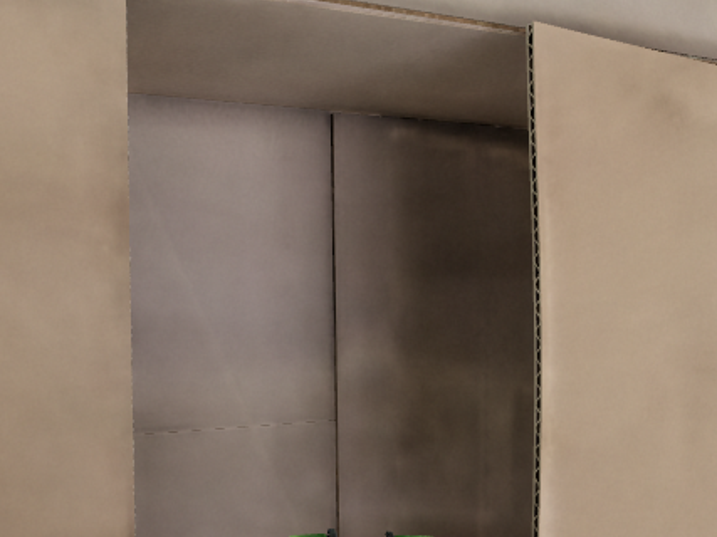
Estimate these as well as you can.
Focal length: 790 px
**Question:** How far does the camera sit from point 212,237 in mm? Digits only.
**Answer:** 291

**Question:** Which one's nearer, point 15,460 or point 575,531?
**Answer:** point 15,460

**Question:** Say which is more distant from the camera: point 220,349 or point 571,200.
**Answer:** point 220,349

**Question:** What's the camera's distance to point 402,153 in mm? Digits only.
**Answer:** 325

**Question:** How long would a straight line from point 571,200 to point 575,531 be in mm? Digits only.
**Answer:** 91

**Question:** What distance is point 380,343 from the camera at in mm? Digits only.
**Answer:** 316

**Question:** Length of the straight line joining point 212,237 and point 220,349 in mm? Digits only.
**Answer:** 42

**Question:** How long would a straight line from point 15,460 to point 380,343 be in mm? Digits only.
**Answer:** 180

